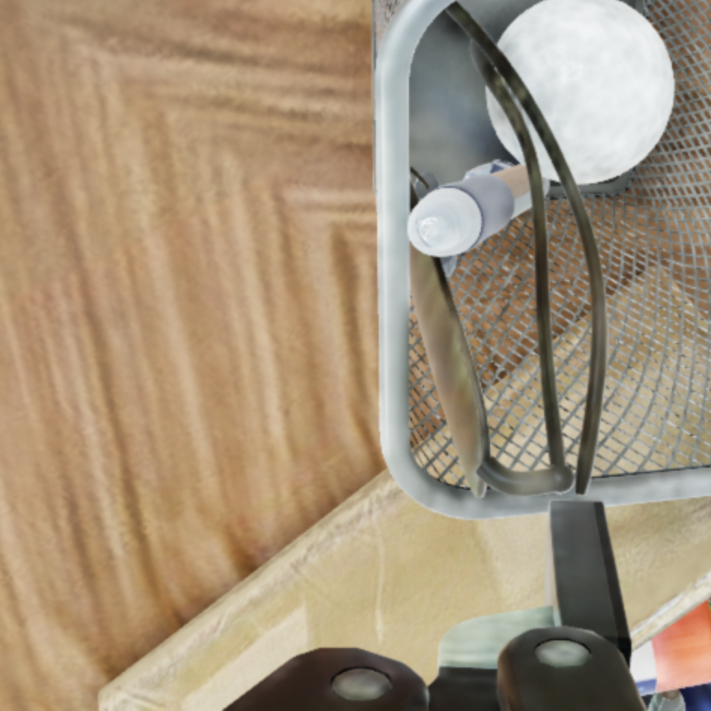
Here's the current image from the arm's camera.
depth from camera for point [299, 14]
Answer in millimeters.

303

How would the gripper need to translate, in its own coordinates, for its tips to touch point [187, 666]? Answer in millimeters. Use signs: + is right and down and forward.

[-109, +105, +164]

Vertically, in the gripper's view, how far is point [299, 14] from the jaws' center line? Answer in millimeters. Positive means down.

-64

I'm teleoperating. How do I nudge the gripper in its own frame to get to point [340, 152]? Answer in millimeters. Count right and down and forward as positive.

[-63, -32, +167]

